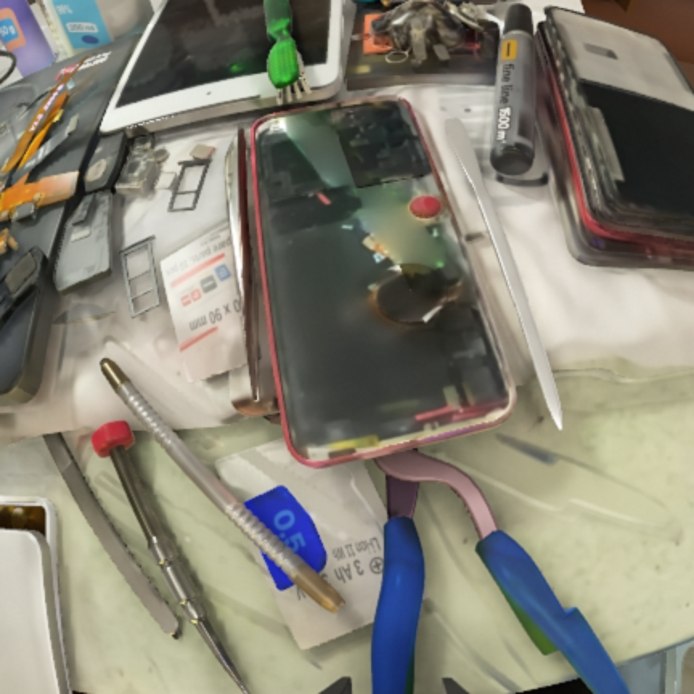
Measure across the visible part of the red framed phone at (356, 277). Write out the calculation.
True span ≈ 7.8 cm
Opposite edges: (263, 298), (468, 253)
Span in the image = √((468 - 263)² + (298 - 253)²) = 210 px
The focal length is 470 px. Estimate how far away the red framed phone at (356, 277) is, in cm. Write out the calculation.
Depth = focal length × true span / span in the image = 470 × 7.8 / 210 = 17.5 cm
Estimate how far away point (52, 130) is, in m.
0.198
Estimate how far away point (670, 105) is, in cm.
18.0
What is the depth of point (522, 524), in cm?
16.3
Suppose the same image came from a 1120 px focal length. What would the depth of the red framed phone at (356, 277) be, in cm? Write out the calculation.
Depth = focal length × true span / span in the image = 1120 × 7.8 / 210 = 41.6 cm
